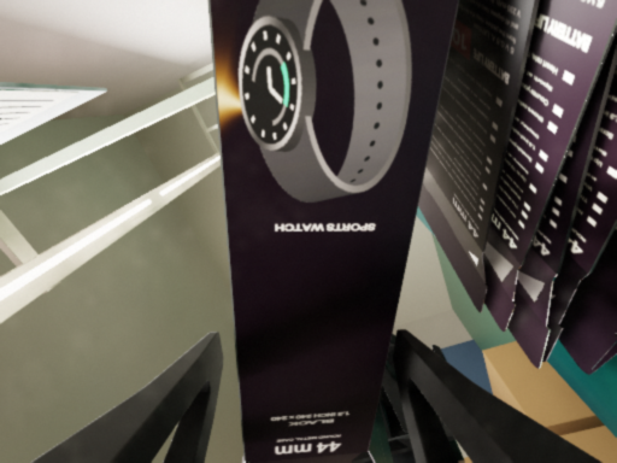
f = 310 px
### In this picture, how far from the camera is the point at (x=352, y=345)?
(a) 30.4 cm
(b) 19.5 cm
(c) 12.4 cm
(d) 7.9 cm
d

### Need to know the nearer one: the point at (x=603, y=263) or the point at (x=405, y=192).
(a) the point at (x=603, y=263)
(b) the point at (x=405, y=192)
b

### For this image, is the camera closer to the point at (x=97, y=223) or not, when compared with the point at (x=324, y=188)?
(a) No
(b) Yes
a

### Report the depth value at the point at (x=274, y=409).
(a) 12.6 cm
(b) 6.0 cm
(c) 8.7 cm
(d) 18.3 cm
c

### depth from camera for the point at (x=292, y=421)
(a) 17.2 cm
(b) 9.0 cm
b

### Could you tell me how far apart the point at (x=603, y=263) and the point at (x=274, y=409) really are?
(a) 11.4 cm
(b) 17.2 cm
a

